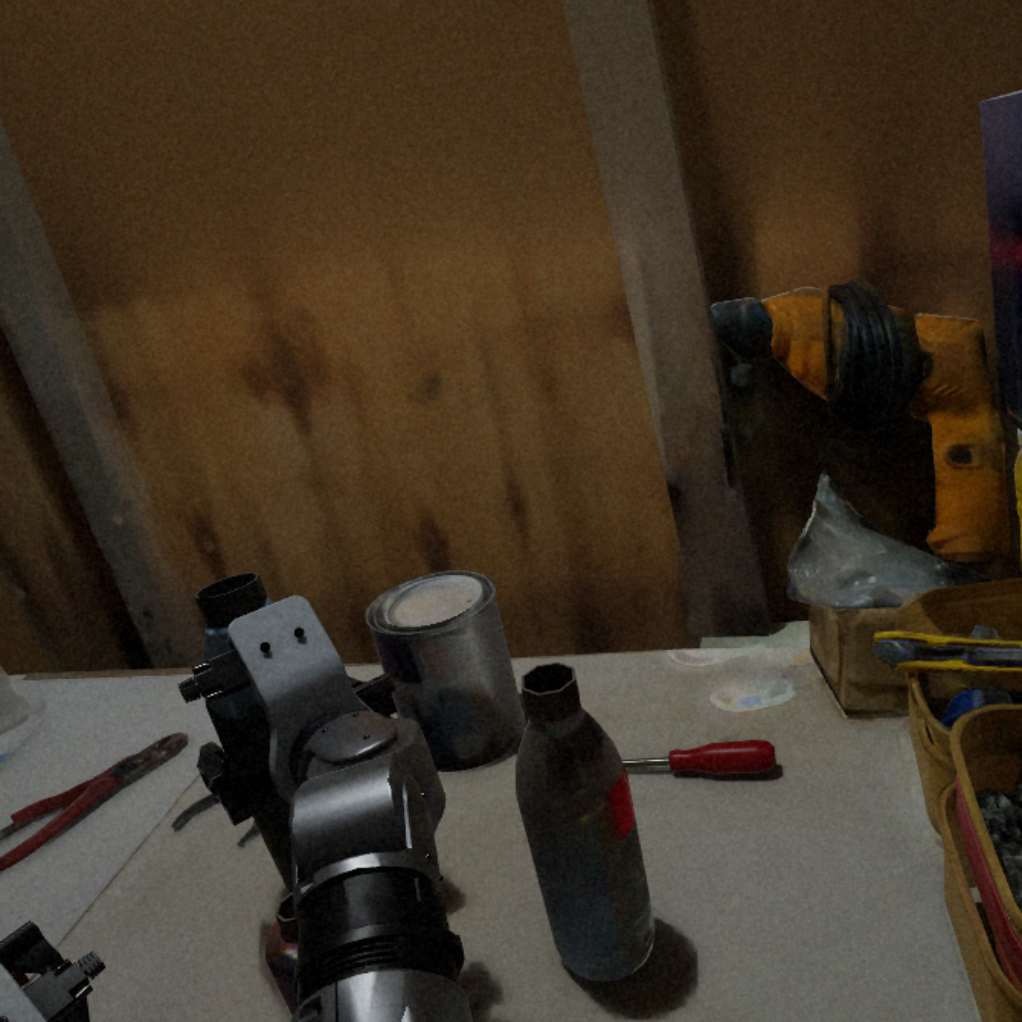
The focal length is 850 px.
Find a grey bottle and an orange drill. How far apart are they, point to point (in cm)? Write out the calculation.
Grey bottle: pixel (612, 938), depth ≈ 48.4 cm
Orange drill: pixel (969, 417), depth ≈ 65.8 cm
Offset across the image ≈ 43.5 cm
Depth offset = 65.8 - 48.4 = 17.4 cm
Distance = √(offset across the image² + depth offset²) = √(43.5² + 17.4²) = 46.9 cm
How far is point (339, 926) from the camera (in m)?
0.311
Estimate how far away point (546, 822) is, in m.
0.450
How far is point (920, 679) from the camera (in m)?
0.620
